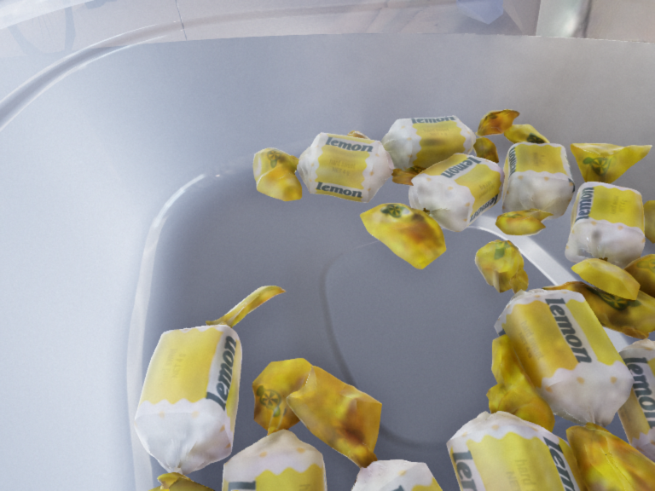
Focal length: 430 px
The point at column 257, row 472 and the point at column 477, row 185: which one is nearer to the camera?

The point at column 257, row 472

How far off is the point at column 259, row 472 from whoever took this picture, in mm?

62 millimeters

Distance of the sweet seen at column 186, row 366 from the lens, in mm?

68 millimeters

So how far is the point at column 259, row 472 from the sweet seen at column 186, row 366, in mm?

19 millimeters

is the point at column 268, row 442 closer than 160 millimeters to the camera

Yes

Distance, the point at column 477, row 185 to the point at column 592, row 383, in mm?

53 millimeters

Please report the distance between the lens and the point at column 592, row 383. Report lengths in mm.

70 millimeters

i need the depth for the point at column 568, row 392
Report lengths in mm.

71 millimeters

